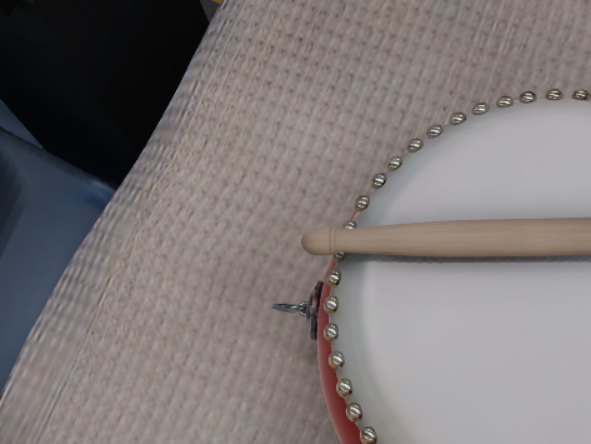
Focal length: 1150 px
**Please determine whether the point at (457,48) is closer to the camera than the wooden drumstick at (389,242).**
nope

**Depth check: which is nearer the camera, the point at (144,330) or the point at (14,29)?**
the point at (144,330)

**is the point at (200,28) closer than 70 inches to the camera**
yep

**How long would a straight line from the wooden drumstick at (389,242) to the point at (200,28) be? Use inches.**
~21.8 inches

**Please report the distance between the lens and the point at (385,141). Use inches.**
~27.2 inches

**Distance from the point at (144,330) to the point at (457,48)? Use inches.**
~10.1 inches

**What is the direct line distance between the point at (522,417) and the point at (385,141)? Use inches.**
~9.5 inches

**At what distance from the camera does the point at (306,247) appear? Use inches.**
~20.7 inches

